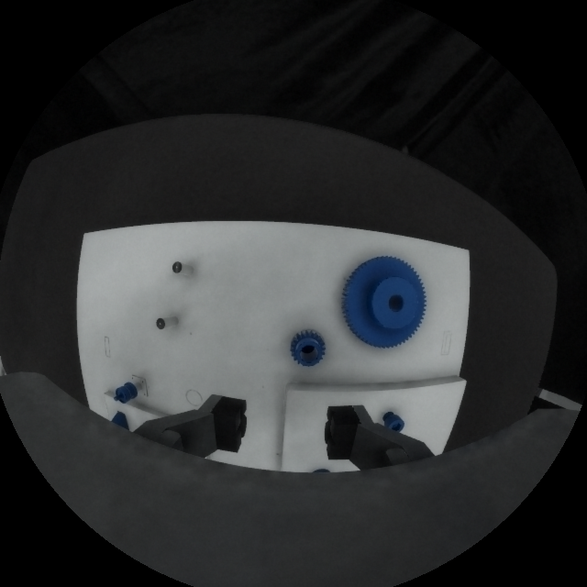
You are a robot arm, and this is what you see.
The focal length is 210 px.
### camera to the blue stepped cylinder at (128, 388) distance pls
[centimeters]
12.4

### Is the blue toothed disc at (371, 329) less than 7 centimeters out from the lens? True or false?
false

### the depth at the spot at (197, 309)? [centimeters]
14.3

